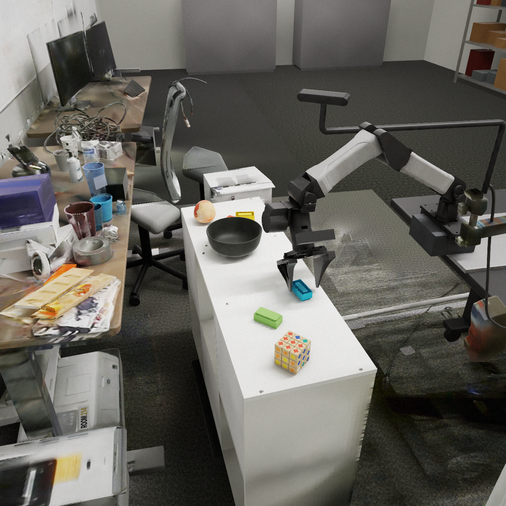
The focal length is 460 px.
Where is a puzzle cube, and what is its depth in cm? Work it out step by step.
Position in the image: (294, 350)
Edges: (283, 368), (300, 335)
Span in pixels = √((300 − 283)² + (368 − 335)²) = 37 px
Real span ≈ 7.8 cm
Depth = focal length × real span ÷ span in pixels = 460 × 7.8 ÷ 37 = 97.0 cm
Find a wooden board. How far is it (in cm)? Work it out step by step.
Position in the image: (85, 289)
Edges: (40, 318), (111, 275)
Span in pixels = √((111 − 40)² + (318 − 275)²) = 83 px
Real span ≈ 23.1 cm
Depth = focal length × real span ÷ span in pixels = 460 × 23.1 ÷ 83 = 128.0 cm
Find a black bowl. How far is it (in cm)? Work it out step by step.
Position in the image: (224, 241)
Edges: (207, 236), (261, 236)
Span in pixels = 261 − 207 = 54 px
Real span ≈ 15.8 cm
Depth = focal length × real span ÷ span in pixels = 460 × 15.8 ÷ 54 = 134.6 cm
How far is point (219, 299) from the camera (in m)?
1.20
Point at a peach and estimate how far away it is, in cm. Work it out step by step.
Position in the image: (205, 214)
Edges: (193, 211), (215, 211)
Span in pixels = 215 − 193 = 22 px
Real span ≈ 7.3 cm
Depth = focal length × real span ÷ span in pixels = 460 × 7.3 ÷ 22 = 152.6 cm
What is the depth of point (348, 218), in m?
3.10
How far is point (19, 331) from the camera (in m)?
1.20
